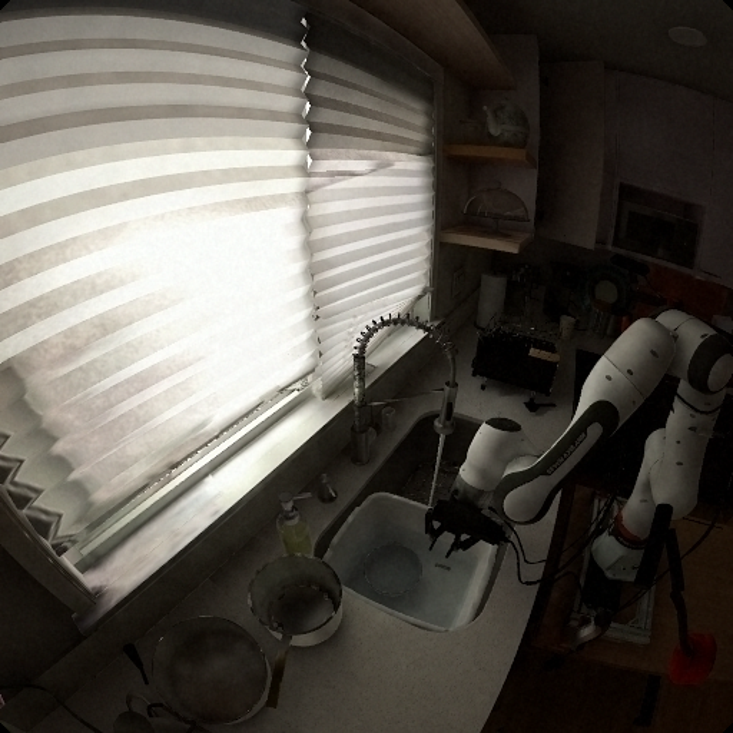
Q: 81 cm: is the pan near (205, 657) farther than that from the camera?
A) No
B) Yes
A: A
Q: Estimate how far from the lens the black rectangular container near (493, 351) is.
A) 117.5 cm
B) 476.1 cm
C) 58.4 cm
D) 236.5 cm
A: A
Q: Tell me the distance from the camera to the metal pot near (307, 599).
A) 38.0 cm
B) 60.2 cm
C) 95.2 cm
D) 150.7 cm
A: B
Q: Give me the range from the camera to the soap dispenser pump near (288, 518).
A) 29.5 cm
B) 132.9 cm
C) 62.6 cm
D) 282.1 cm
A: C
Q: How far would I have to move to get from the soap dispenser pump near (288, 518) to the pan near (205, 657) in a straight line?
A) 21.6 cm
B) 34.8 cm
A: B
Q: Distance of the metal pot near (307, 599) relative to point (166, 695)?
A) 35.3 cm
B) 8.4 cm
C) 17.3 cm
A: A
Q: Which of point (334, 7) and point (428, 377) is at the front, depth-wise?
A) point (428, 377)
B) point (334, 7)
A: B
